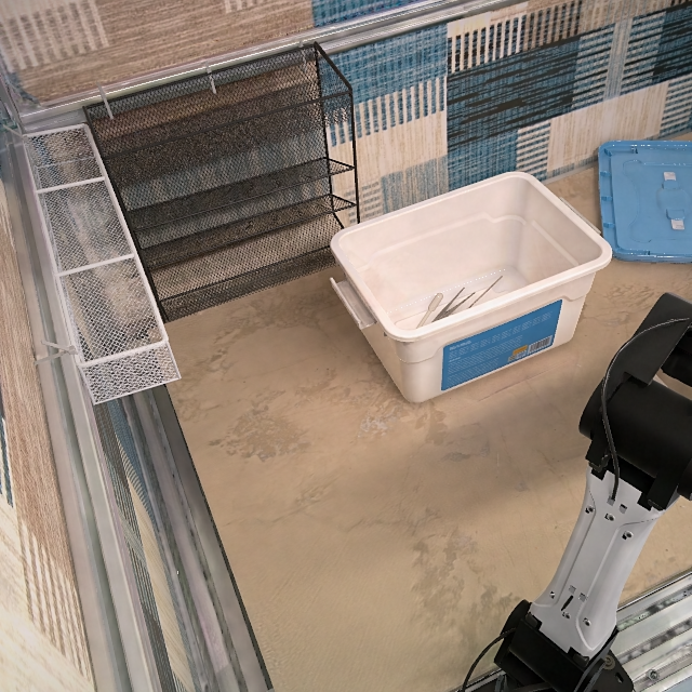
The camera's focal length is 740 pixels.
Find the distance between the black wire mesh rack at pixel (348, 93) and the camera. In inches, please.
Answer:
37
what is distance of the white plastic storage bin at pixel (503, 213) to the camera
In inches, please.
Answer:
45
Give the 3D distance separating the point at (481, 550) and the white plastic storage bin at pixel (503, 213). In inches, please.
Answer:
21
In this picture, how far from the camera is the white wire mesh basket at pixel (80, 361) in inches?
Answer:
25
